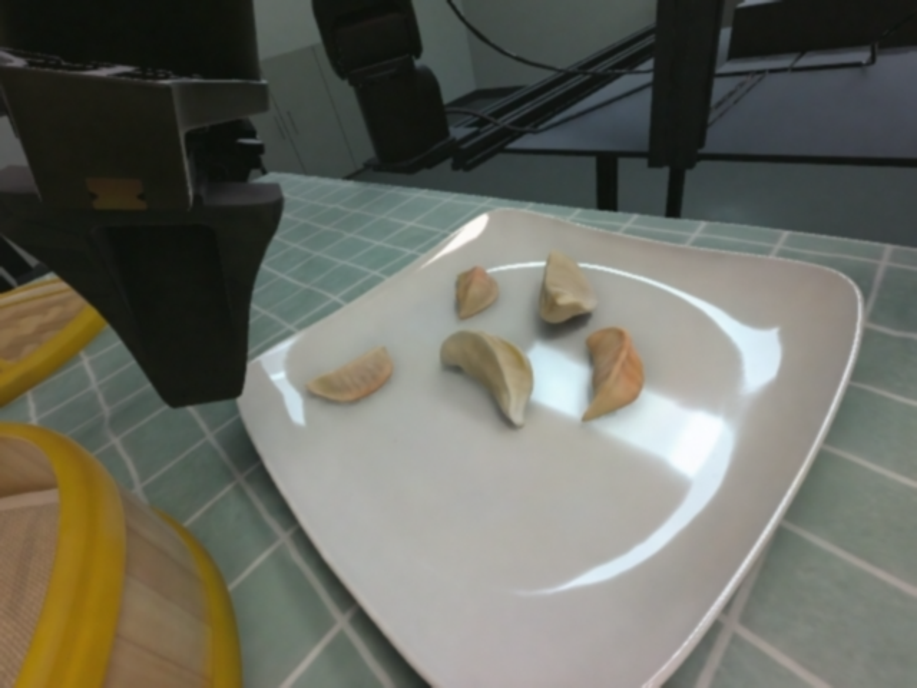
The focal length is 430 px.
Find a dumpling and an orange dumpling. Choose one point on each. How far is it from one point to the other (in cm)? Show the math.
Dumpling: at (559, 303), depth ≈ 20.3 cm
Orange dumpling: at (609, 381), depth ≈ 17.3 cm
Difference across the image ≈ 3.7 cm
Depth difference = 20.3 - 17.3 = 3.0 cm
Total distance = sqrt(difference across the image^2 + depth difference^2) = sqrt(3.7^2 + 3.0^2) = 4.8 cm
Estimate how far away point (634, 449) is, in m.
0.17
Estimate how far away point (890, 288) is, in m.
0.21
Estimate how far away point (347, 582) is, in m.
0.14
